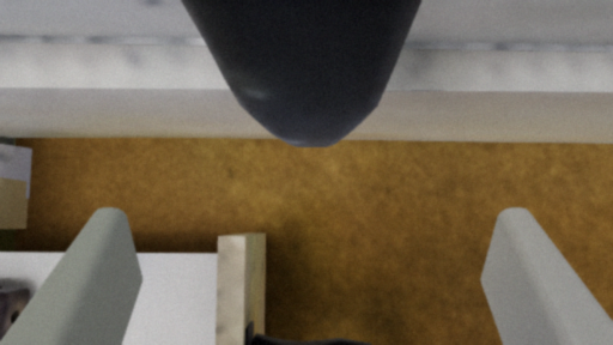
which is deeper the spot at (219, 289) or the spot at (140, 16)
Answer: spot at (219, 289)
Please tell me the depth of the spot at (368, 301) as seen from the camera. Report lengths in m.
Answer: 0.466
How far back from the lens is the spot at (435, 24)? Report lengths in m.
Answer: 0.216
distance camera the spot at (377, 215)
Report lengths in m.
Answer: 0.472
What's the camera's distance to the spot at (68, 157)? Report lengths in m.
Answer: 0.476
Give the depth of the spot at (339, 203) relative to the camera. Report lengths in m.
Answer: 0.473
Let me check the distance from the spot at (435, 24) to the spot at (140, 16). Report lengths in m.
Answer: 0.120
